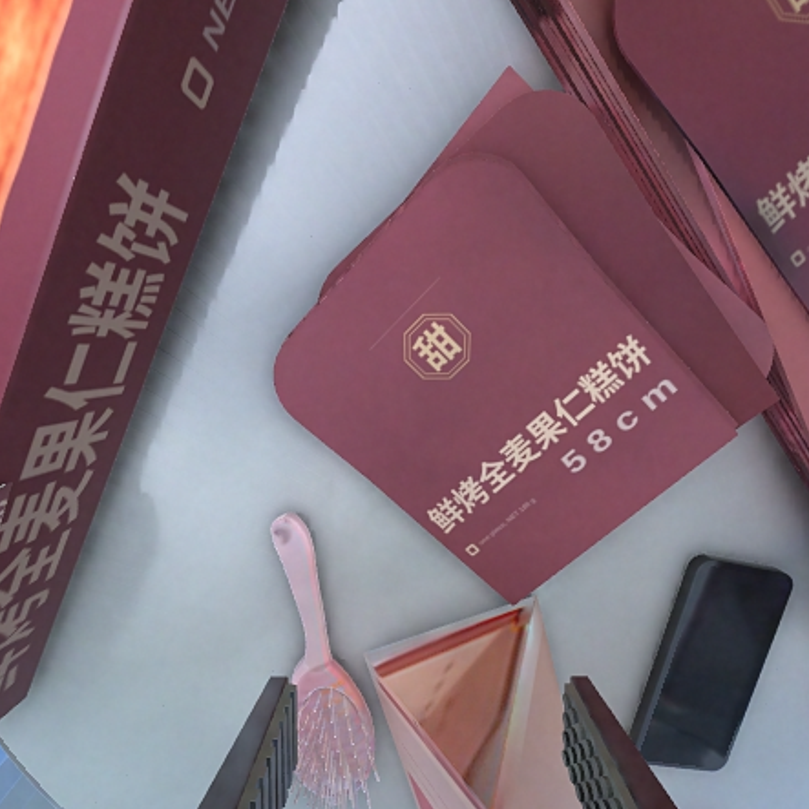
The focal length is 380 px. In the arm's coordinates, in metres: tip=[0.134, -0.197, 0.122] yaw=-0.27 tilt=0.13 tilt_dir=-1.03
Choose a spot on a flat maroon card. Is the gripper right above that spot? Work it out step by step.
Flat maroon card: at (541, 126)
Where the gripper would land: (400, 514)
Offset right in the picture: about 0.061 m
Offset up in the picture: about 0.195 m
Picture right, in the arm's axes = (cos(yaw), sin(yaw)) = (cos(-0.27), sin(-0.27)) = (0.964, -0.267)
Picture up, in the arm's axes = (-sin(yaw), cos(yaw)) = (0.267, 0.964)
Move = offset right * picture right + offset up * picture up = 0.061 * (0.964, -0.267) + 0.195 * (0.267, 0.964) = (0.111, 0.172) m
Target = tip + move = (0.134, -0.197) + (0.111, 0.172) = (0.245, -0.025) m
Length of the move = sqrt(0.111^2 + 0.172^2) = 0.205 m
Lined up (within 0.02 m)? 0.205 >= 0.02, so no
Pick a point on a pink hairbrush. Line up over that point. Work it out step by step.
Pink hairbrush: at (327, 713)
Where the gripper would land: (400, 514)
Offset right in the picture: about -0.043 m
Offset up in the picture: about -0.108 m
Picture right, in the arm's axes = (cos(yaw), sin(yaw)) = (cos(-0.27), sin(-0.27)) = (0.964, -0.267)
Picture up, in the arm's axes = (-sin(yaw), cos(yaw)) = (0.267, 0.964)
Move = offset right * picture right + offset up * picture up = -0.043 * (0.964, -0.267) + (-0.108) * (0.267, 0.964) = (-0.070, -0.093) m
Target = tip + move = (0.134, -0.197) + (-0.070, -0.093) = (0.064, -0.290) m
Length of the move = sqrt((-0.070)^2 + (-0.093)^2) = 0.116 m
Already lined up (within 0.02 m)? 0.116 >= 0.02, so no
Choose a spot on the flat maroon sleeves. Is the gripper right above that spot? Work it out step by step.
Flat maroon sleeves: at (530, 448)
Where the gripper would land: (400, 514)
Offset right in the picture: about 0.068 m
Offset up in the picture: about 0.045 m
Picture right, in the arm's axes = (cos(yaw), sin(yaw)) = (cos(-0.27), sin(-0.27)) = (0.964, -0.267)
Picture up, in the arm's axes = (-sin(yaw), cos(yaw)) = (0.267, 0.964)
Move = offset right * picture right + offset up * picture up = 0.068 * (0.964, -0.267) + 0.045 * (0.267, 0.964) = (0.078, 0.025) m
Target = tip + move = (0.134, -0.197) + (0.078, 0.025) = (0.212, -0.172) m
Length of the move = sqrt(0.078^2 + 0.025^2) = 0.082 m
Lined up (within 0.02 m)? 0.082 >= 0.02, so no
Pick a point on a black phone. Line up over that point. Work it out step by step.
Black phone: at (713, 623)
Where the gripper would land: (400, 514)
Offset right in the picture: about 0.198 m
Offset up in the picture: about -0.078 m
Picture right, in the arm's axes = (cos(yaw), sin(yaw)) = (cos(-0.27), sin(-0.27)) = (0.964, -0.267)
Picture up, in the arm's axes = (-sin(yaw), cos(yaw)) = (0.267, 0.964)
Move = offset right * picture right + offset up * picture up = 0.198 * (0.964, -0.267) + (-0.078) * (0.267, 0.964) = (0.170, -0.128) m
Target = tip + move = (0.134, -0.197) + (0.170, -0.128) = (0.304, -0.325) m
Length of the move = sqrt(0.170^2 + (-0.128)^2) = 0.213 m
Already lined up (within 0.02 m)? 0.213 >= 0.02, so no
